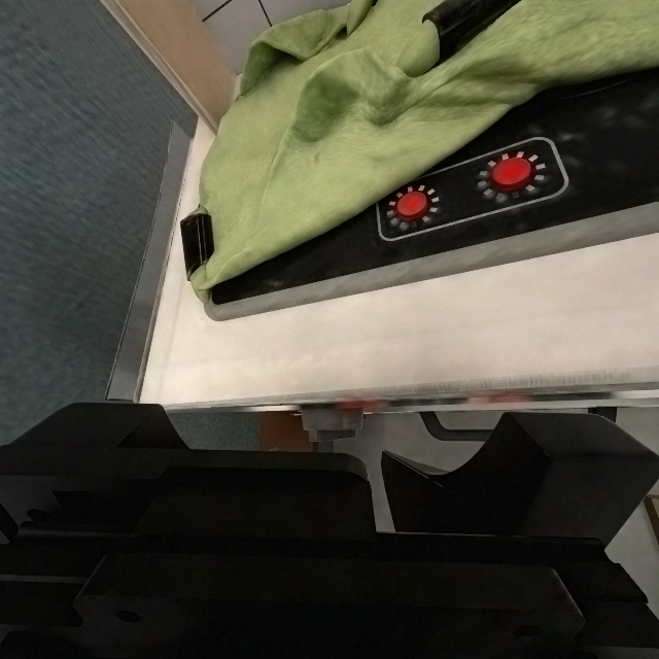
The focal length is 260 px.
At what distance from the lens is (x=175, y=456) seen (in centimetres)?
3.8

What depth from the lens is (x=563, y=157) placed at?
9.5 centimetres

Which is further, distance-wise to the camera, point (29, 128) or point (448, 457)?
point (448, 457)

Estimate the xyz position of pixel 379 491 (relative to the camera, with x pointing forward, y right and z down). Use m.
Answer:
(0.562, 0.108, 0.352)

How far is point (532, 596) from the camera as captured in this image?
2.5 centimetres

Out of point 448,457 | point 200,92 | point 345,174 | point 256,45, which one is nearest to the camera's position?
point 345,174

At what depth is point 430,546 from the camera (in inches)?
1.37

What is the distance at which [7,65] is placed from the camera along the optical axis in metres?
0.188

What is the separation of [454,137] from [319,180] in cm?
5.8

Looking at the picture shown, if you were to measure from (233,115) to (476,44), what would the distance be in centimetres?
14.8

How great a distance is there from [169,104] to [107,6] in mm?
215

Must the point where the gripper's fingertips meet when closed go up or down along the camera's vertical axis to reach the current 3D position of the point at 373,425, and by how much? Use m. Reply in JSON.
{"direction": "down", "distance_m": 0.152}

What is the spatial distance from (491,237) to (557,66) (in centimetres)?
5.9

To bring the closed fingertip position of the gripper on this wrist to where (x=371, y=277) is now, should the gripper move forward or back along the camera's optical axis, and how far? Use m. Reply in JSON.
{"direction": "back", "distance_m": 0.038}

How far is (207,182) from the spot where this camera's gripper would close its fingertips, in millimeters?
192

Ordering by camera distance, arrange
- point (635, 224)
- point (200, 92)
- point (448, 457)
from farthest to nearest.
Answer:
1. point (448, 457)
2. point (200, 92)
3. point (635, 224)

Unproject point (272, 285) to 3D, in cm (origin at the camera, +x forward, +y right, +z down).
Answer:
(13.4, -3.0, -2.3)

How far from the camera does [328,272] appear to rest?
0.122 meters

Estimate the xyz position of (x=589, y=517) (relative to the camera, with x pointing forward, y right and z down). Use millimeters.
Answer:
(46, 46, 34)

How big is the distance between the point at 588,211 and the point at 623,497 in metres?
0.088

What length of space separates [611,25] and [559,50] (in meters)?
0.016

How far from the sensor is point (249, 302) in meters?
0.137

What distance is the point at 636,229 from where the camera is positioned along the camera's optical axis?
0.265ft

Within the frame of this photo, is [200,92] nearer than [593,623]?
No

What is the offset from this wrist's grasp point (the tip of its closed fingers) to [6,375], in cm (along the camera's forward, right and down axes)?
(1.7, -20.9, -4.4)

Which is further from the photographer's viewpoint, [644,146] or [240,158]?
[240,158]

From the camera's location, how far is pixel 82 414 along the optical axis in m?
0.048
